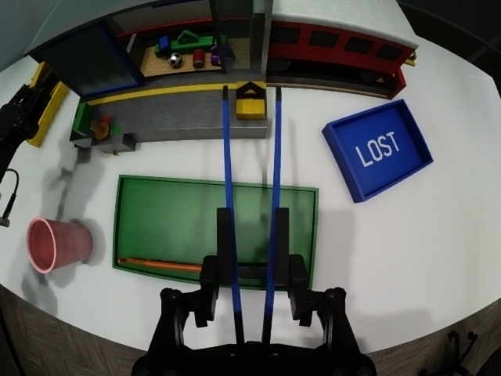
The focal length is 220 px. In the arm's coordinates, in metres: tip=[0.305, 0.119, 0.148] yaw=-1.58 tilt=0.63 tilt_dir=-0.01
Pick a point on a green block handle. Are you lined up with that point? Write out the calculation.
Green block handle: pixel (88, 113)
Spot straight below the gripper: (251, 244)
Offset right in the image ≈ -0.186 m
Offset up in the image ≈ 0.141 m
Image right, in the arm's axes = (cos(yaw), sin(yaw)) = (cos(-1.58), sin(-1.58)) = (-0.009, -1.000)
Image up, in the arm's axes = (-sin(yaw), cos(yaw)) = (1.000, -0.009)
Move = offset right × image right + offset up × image up = -0.186 × (-0.009, -1.000) + 0.141 × (1.000, -0.009) = (0.143, 0.185) m
Target = tip + move = (0.305, 0.119) + (0.143, 0.185) = (0.448, 0.304) m
Distance to move = √(0.143² + 0.185²) = 0.234 m
Lined up (within 0.02 m)? 0.234 ≥ 0.02, so no
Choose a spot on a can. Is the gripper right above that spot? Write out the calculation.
Can: pixel (196, 59)
Spot straight below the gripper: (251, 244)
Offset right in the image ≈ -0.077 m
Offset up in the image ≈ 0.246 m
Image right, in the arm's axes = (cos(yaw), sin(yaw)) = (cos(-1.58), sin(-1.58)) = (-0.009, -1.000)
Image up, in the arm's axes = (-sin(yaw), cos(yaw)) = (1.000, -0.009)
Move = offset right × image right + offset up × image up = -0.077 × (-0.009, -1.000) + 0.246 × (1.000, -0.009) = (0.247, 0.075) m
Target = tip + move = (0.305, 0.119) + (0.247, 0.075) = (0.552, 0.194) m
Distance to move = √(0.247² + 0.075²) = 0.258 m
Lined up (within 0.02 m)? 0.258 ≥ 0.02, so no
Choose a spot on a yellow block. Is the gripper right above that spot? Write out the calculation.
Yellow block: pixel (251, 96)
Spot straight below the gripper: (251, 244)
Offset right in the image ≈ 0.001 m
Offset up in the image ≈ 0.160 m
Image right, in the arm's axes = (cos(yaw), sin(yaw)) = (cos(-1.58), sin(-1.58)) = (-0.009, -1.000)
Image up, in the arm's axes = (-sin(yaw), cos(yaw)) = (1.000, -0.009)
Move = offset right × image right + offset up × image up = 0.001 × (-0.009, -1.000) + 0.160 × (1.000, -0.009) = (0.160, -0.002) m
Target = tip + move = (0.305, 0.119) + (0.160, -0.002) = (0.465, 0.117) m
Distance to move = √(0.160² + (-0.002)²) = 0.160 m
Lined up (within 0.02 m)? 0.160 ≥ 0.02, so no
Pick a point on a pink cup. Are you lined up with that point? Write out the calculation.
Pink cup: pixel (59, 251)
Spot straight below the gripper: (251, 244)
Offset right in the image ≈ -0.219 m
Offset up in the image ≈ -0.015 m
Image right, in the arm's axes = (cos(yaw), sin(yaw)) = (cos(-1.58), sin(-1.58)) = (-0.009, -1.000)
Image up, in the arm's axes = (-sin(yaw), cos(yaw)) = (1.000, -0.009)
Move = offset right × image right + offset up × image up = -0.219 × (-0.009, -1.000) + (-0.015) × (1.000, -0.009) = (-0.013, 0.219) m
Target = tip + move = (0.305, 0.119) + (-0.013, 0.219) = (0.292, 0.338) m
Distance to move = √((-0.013)² + 0.219²) = 0.219 m
Lined up (within 0.02 m)? 0.219 ≥ 0.02, so no
